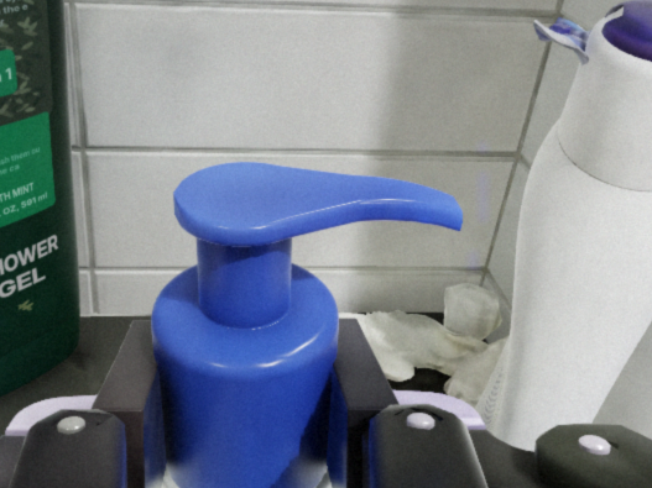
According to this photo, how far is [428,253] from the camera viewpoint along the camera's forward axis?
1.346 ft

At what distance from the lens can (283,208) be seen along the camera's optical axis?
0.313 ft

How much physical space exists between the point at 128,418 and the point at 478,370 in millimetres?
278

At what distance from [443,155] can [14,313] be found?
22.8 cm

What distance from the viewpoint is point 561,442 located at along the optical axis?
0.09 m

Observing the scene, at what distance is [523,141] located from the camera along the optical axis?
0.38m

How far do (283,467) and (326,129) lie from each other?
0.26m

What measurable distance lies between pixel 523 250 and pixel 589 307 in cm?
2.0

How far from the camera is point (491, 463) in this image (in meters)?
0.09

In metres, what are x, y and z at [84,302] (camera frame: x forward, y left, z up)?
(0.390, 0.138, -0.033)

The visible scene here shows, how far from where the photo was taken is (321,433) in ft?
0.37

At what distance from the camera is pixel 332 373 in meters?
0.11

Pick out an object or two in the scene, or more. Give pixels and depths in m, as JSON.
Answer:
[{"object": "white bottle", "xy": [634, 203], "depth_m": 0.162}]

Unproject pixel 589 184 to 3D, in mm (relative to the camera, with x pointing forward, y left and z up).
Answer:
(165, -58, 14)

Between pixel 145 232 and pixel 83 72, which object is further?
pixel 145 232

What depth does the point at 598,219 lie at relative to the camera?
0.16 metres
